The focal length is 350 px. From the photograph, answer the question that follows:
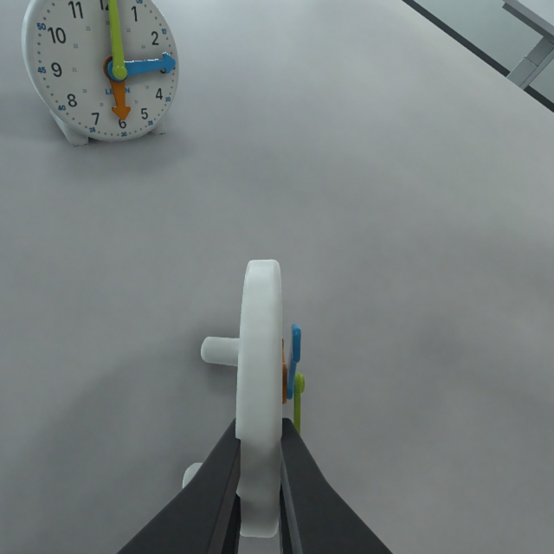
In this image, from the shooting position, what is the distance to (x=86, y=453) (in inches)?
5.78

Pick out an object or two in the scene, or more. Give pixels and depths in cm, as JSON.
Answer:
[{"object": "white teaching clock", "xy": [259, 354], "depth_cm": 9.0}]

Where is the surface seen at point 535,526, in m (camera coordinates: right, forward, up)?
(0.148, 0.200, -0.143)

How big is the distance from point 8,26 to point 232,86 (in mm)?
180

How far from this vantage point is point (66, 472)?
141mm

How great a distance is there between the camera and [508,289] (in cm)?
31.8

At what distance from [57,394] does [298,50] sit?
456 millimetres

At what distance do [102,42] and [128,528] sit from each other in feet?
0.83

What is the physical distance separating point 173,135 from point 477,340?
0.28 meters

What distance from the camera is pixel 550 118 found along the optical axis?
2.216ft

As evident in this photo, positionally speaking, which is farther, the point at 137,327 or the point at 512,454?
the point at 512,454

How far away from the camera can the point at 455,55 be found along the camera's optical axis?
26.75 inches

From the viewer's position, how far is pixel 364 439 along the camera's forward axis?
7.59 inches

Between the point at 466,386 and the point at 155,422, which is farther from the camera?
the point at 466,386

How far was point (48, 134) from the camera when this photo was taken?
230 mm

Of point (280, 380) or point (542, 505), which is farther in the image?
point (542, 505)

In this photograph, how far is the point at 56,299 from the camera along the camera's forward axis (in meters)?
0.18

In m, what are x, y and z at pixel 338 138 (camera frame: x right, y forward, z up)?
(0.063, 0.356, 0.141)
